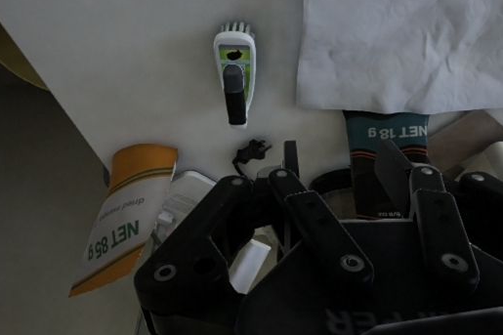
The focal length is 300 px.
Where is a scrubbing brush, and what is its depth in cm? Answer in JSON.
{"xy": [237, 90], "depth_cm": 27.1}
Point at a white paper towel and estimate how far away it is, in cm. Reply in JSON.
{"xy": [421, 32], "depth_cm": 30.4}
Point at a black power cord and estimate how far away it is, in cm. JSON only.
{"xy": [257, 153], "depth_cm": 42.1}
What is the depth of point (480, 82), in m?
0.345
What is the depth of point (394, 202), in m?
0.145
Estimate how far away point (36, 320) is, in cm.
58.7
